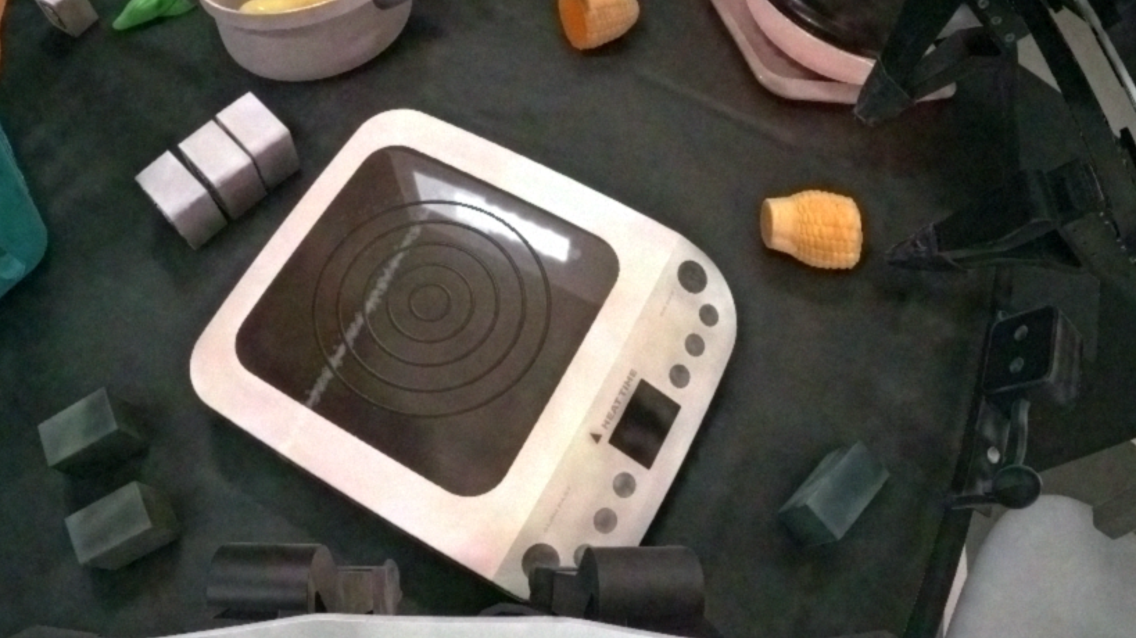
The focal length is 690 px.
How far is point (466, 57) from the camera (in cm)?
33.5
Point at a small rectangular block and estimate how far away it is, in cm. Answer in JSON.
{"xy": [128, 519], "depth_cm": 23.6}
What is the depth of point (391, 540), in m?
0.26
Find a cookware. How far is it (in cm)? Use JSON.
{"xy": [864, 14], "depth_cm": 29.0}
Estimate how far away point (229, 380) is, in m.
0.25
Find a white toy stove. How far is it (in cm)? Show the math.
Location: (383, 380)
Edge pixels: (280, 227), (679, 466)
Apparent size = sqrt((679 - 280)^2 + (466 - 227)^2) = 465 px
Real size: about 18.1 cm
Distance = focal length * real size / apparent size = 690 * 18.1 / 465 = 26.9 cm
